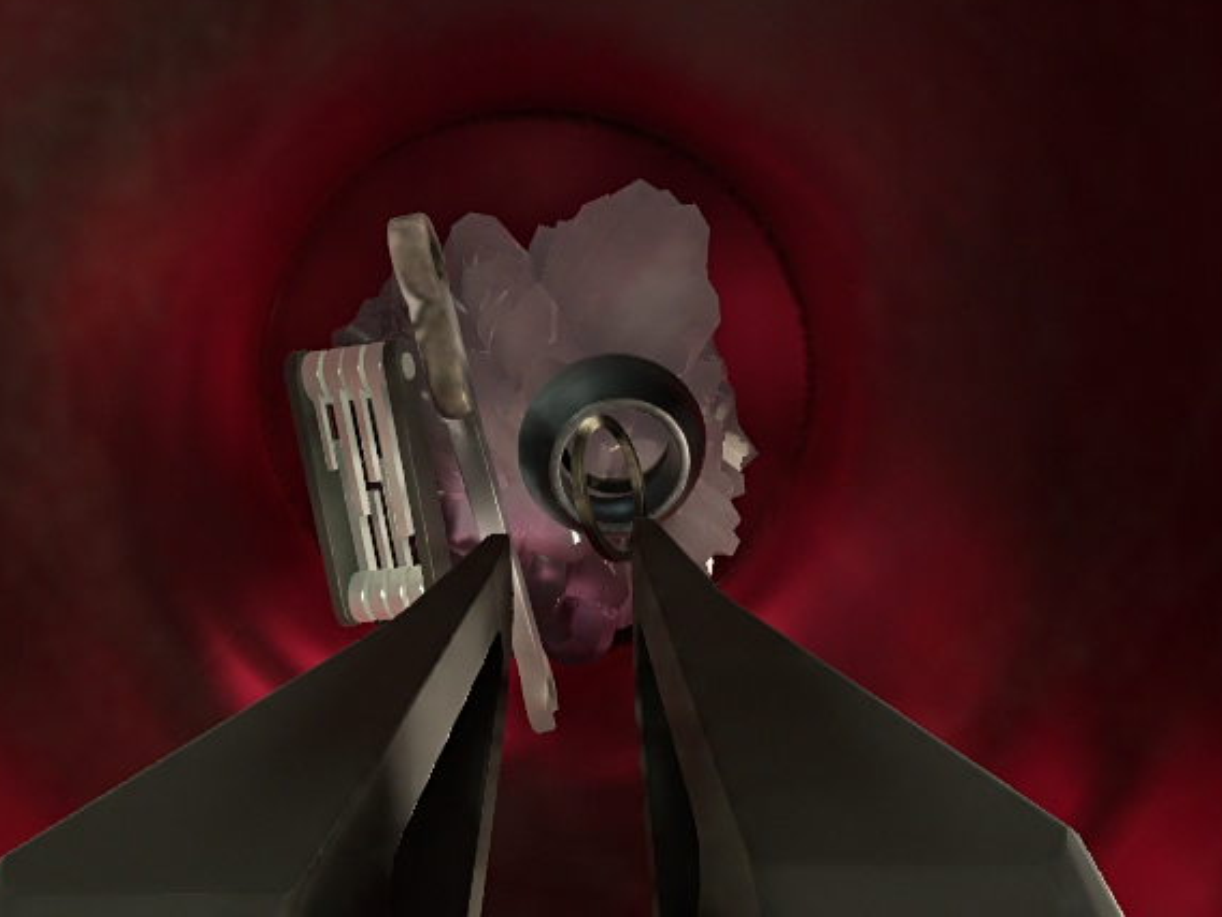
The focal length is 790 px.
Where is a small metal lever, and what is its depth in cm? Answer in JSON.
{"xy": [431, 274], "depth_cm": 17.3}
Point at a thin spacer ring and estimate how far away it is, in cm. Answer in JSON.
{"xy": [599, 549], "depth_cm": 16.6}
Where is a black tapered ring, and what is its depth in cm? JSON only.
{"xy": [538, 440], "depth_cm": 18.1}
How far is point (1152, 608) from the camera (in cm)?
12.2
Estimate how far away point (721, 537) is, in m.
0.220
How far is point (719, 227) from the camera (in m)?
0.227
